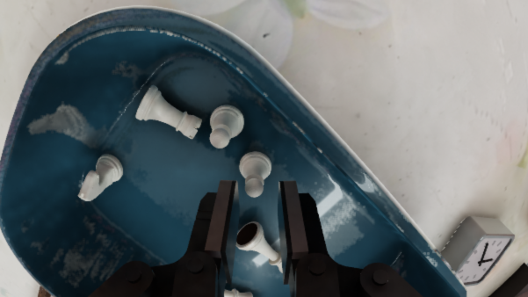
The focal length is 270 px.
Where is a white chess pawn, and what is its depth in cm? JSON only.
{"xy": [251, 171], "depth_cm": 12.5}
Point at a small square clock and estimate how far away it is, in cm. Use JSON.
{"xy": [474, 257], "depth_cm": 14.3}
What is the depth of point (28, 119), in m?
0.066
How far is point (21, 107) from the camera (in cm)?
6.2
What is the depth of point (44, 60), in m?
0.057
